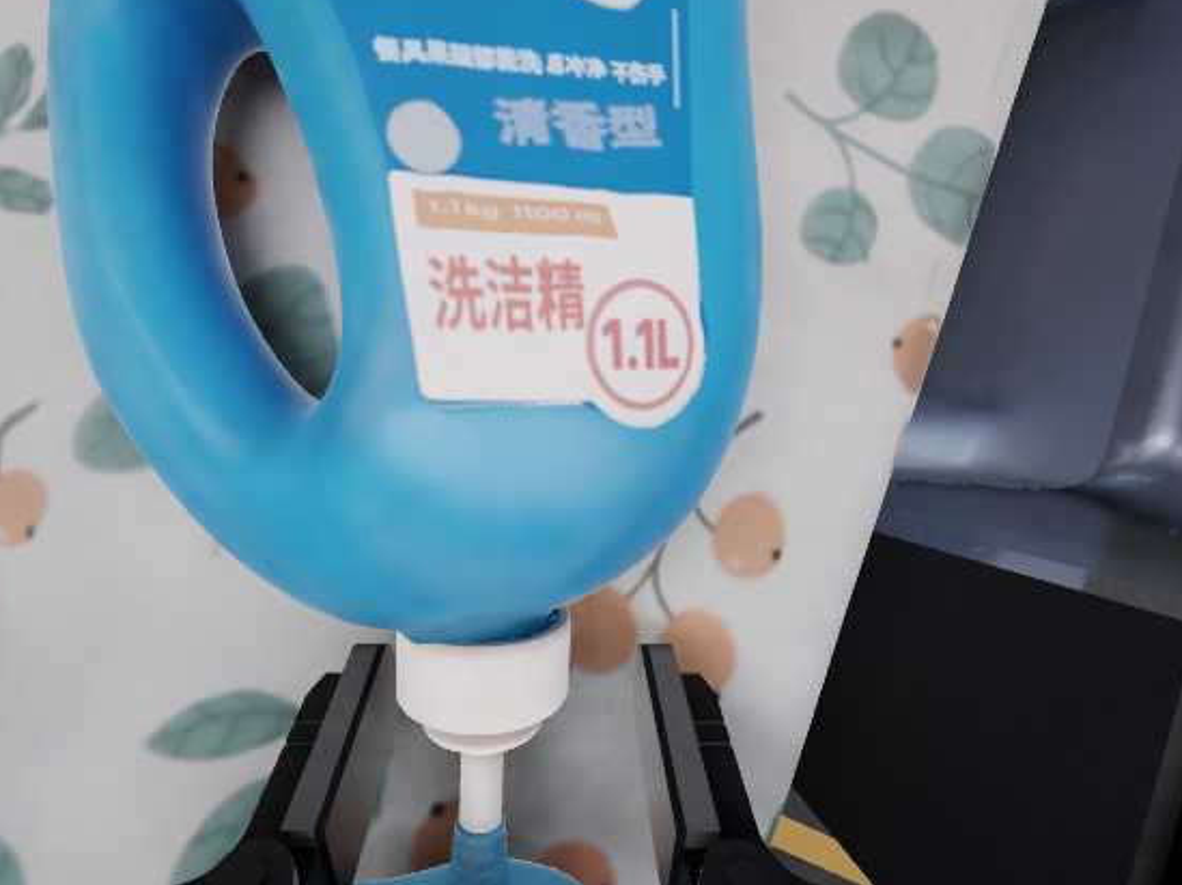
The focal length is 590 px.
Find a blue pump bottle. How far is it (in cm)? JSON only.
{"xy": [580, 319], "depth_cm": 8.9}
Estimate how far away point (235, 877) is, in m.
0.08
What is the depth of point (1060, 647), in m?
0.21
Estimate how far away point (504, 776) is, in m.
0.15
